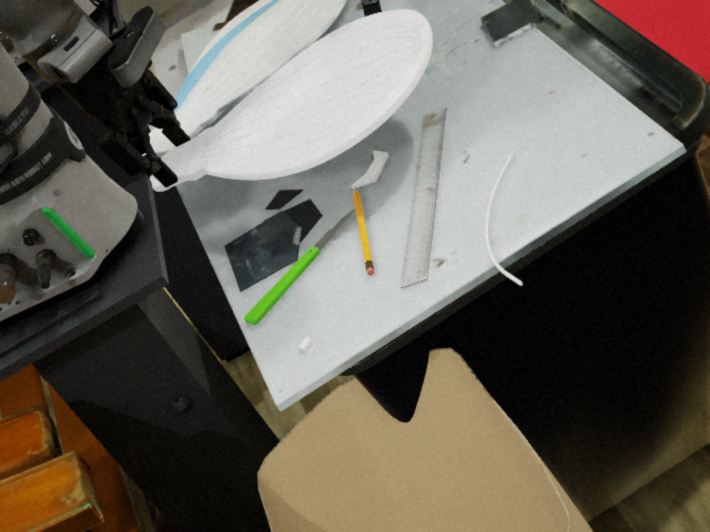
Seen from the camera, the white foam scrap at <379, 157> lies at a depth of 1.74 m.
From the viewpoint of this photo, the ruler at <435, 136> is 1.72 m away.
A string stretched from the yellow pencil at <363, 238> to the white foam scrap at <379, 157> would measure 0.15 m.
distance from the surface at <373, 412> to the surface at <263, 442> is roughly 0.20 m
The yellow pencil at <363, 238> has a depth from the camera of 1.63 m.
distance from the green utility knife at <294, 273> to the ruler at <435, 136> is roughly 0.23 m
